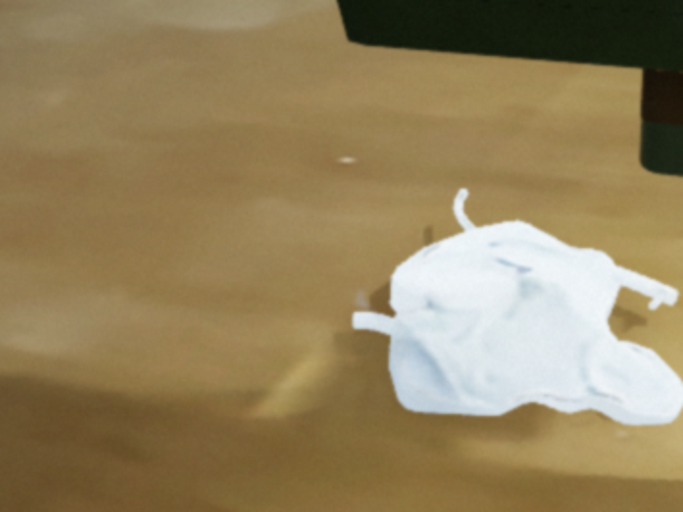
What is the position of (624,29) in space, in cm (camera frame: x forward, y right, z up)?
(9.5, 2.2, 1.7)

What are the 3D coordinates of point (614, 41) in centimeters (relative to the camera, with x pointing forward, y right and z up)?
(9.6, 2.1, 1.7)

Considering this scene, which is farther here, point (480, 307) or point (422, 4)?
point (480, 307)

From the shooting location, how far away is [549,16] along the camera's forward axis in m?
0.096

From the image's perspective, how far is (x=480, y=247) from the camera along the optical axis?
23.6 centimetres

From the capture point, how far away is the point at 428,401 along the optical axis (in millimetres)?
208

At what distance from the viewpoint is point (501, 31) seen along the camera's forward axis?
0.099 m

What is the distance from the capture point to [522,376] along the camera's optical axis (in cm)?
21.3

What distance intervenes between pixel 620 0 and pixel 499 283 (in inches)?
5.14

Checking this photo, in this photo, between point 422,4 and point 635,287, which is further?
point 635,287

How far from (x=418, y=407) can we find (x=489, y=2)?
121 millimetres

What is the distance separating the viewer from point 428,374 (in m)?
0.211

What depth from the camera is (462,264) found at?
0.232 m

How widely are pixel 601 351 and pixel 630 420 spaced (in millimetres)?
14

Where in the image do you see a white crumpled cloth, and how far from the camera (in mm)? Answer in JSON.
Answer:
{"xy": [501, 316], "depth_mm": 216}

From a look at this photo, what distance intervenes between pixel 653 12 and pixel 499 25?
0.48 inches

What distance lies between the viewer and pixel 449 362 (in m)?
0.213
